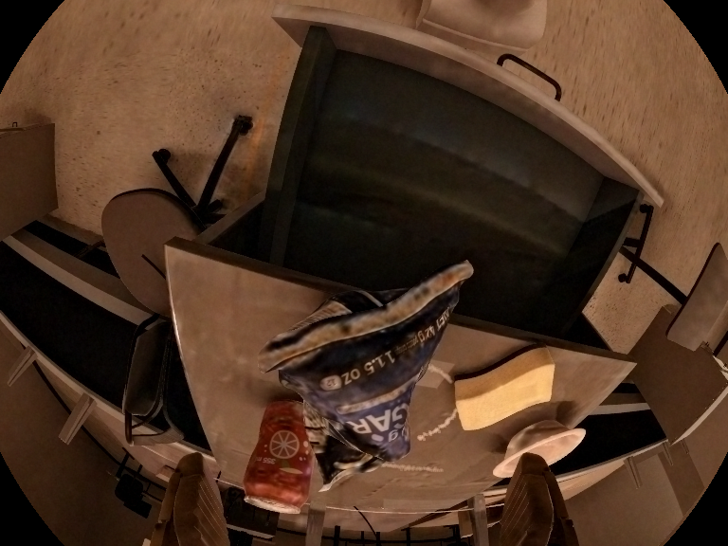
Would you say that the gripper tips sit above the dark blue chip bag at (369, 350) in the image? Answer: no
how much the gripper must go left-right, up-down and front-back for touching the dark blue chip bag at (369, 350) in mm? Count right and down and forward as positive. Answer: (3, -39, 47)
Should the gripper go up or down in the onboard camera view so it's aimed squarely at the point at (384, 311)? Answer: up
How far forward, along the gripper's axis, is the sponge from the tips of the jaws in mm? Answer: 120
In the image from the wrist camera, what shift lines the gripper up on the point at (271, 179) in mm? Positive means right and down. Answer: (-107, -162)
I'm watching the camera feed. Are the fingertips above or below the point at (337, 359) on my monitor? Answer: below
